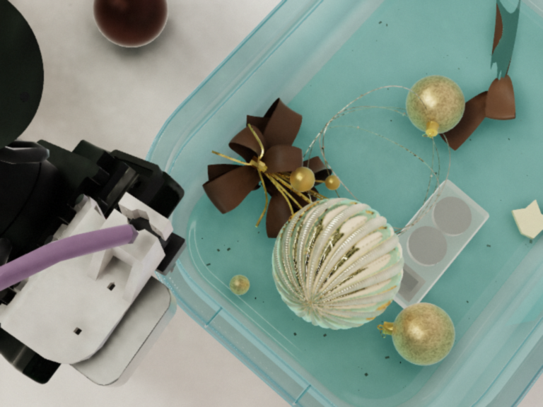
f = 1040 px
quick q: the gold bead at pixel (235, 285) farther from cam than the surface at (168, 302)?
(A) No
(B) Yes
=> B
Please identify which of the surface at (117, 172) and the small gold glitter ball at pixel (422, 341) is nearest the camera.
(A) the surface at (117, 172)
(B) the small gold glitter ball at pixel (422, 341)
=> A
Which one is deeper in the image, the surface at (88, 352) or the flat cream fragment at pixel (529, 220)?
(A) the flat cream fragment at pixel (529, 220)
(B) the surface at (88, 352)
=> A
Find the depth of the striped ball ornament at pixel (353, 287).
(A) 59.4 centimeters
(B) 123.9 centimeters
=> A
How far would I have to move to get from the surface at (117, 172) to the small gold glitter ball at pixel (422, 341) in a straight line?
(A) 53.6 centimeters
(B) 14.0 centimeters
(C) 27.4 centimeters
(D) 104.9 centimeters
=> C
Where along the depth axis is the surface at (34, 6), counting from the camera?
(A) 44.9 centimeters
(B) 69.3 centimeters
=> B
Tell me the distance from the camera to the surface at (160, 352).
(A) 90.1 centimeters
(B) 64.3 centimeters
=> B
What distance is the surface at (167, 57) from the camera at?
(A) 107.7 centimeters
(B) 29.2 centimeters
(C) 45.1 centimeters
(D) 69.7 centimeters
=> D
